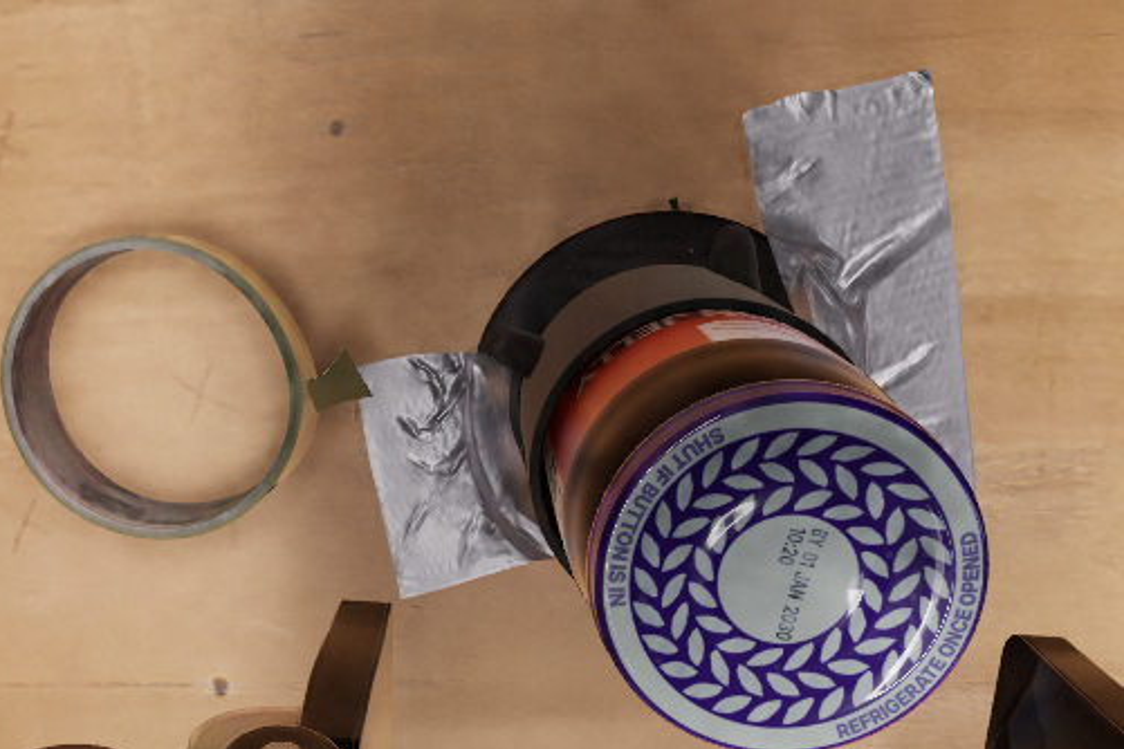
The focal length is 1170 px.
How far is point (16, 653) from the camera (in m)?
0.359
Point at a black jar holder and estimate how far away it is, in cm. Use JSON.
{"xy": [494, 407], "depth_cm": 32.3}
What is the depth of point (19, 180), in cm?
32.2
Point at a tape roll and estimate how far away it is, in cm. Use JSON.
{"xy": [102, 496], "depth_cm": 33.0}
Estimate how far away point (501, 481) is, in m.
0.330
